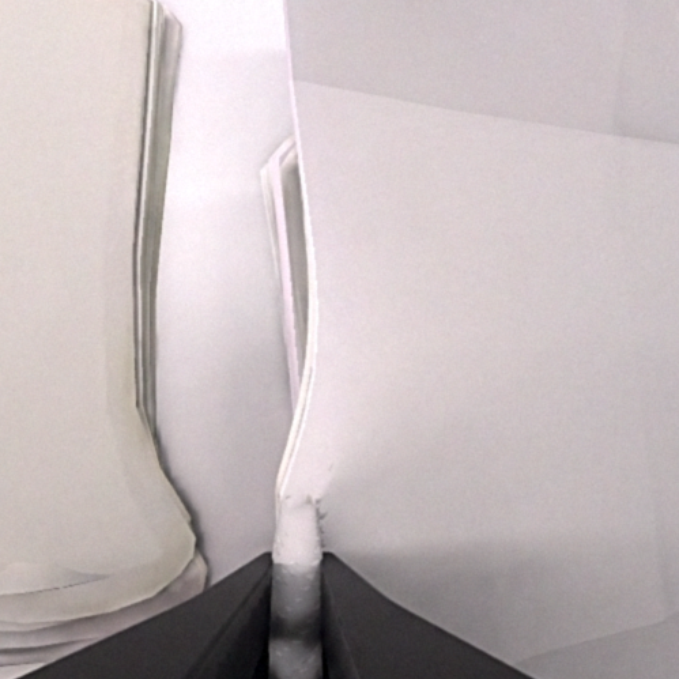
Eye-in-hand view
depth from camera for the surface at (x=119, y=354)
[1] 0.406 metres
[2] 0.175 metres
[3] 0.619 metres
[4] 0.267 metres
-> [2]
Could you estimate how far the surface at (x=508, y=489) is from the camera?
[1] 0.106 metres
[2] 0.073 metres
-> [1]
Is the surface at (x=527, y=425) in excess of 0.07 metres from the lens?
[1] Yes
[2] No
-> [1]
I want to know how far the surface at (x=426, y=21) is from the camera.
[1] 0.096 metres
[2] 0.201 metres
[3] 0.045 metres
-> [1]
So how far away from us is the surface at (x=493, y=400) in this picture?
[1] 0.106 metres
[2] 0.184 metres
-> [1]
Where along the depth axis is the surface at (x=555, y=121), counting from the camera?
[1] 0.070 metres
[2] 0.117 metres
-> [2]
